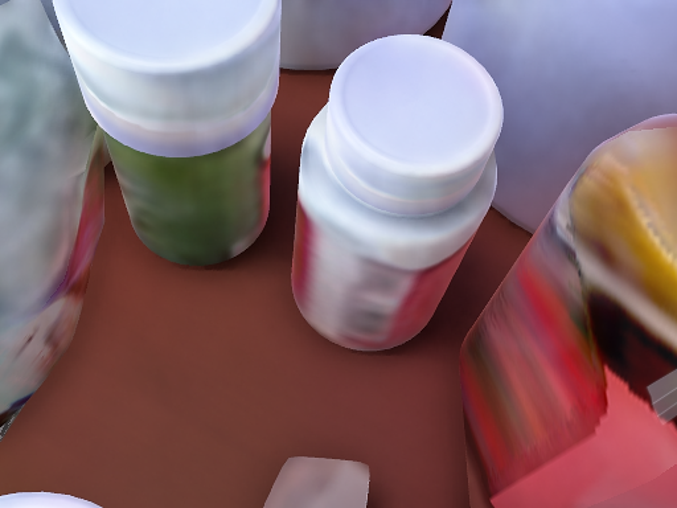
How much more remote from the camera is the pill bottle at [390, 175] than the spot at [595, 385]?
Answer:
~2.2 centimetres.
Estimate the camera's range to the spot at [355, 160].
Answer:
~16.2 centimetres.
The spot at [8, 300] vs the spot at [569, 257], which is nearer the lens?
Answer:
The spot at [569, 257].
